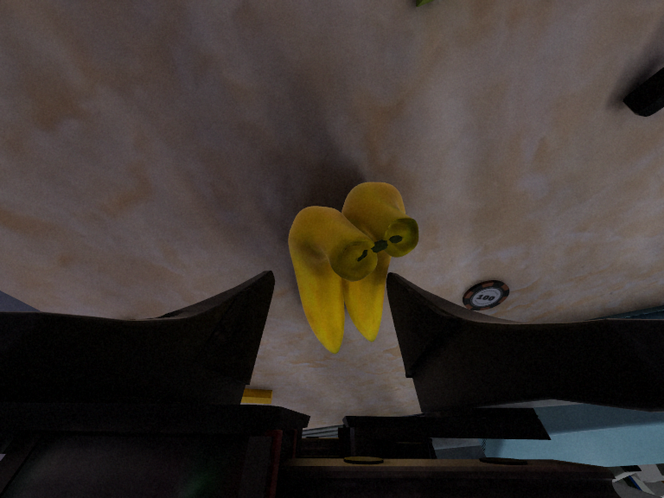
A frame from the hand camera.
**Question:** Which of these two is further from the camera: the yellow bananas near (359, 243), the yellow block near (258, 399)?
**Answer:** The more distant is the yellow block.

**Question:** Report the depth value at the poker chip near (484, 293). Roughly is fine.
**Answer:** Close to 0.19 metres.

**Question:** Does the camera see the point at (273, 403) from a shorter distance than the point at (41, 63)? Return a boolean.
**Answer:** False

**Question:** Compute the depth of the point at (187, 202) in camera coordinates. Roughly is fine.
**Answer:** Close to 0.14 metres.

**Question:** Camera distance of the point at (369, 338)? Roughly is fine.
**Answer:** Estimated at 0.19 metres.

